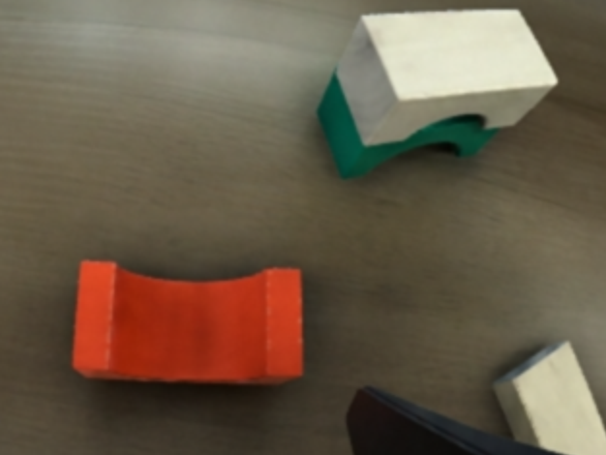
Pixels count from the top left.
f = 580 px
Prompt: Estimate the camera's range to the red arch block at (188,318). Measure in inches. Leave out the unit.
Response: 6.5

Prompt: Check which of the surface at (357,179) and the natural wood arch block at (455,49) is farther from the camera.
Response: surface at (357,179)

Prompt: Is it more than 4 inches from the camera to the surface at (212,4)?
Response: Yep.

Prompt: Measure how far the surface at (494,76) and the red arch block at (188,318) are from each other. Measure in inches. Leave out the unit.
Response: 4.5

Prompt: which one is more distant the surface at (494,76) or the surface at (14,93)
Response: surface at (14,93)

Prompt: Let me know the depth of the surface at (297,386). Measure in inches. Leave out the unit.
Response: 6.9

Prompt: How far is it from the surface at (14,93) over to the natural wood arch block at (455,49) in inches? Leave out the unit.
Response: 6.0

